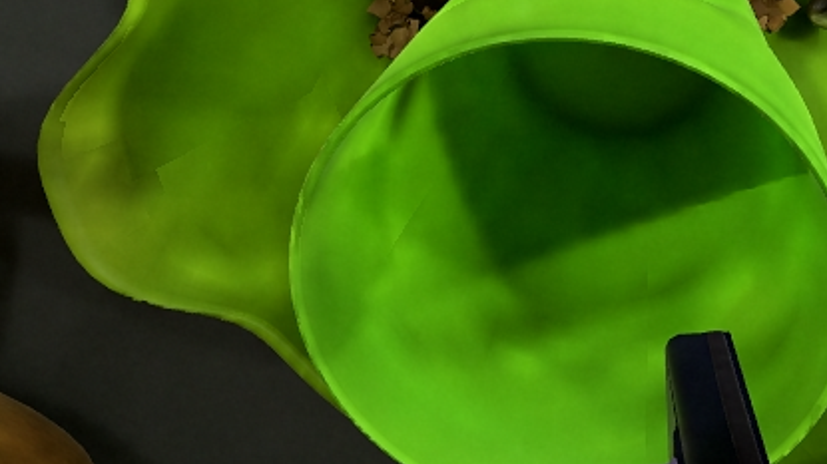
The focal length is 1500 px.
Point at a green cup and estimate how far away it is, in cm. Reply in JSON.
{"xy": [674, 196], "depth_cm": 30.8}
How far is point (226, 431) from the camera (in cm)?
37.7
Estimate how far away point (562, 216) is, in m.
0.308
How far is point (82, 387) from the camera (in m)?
0.375
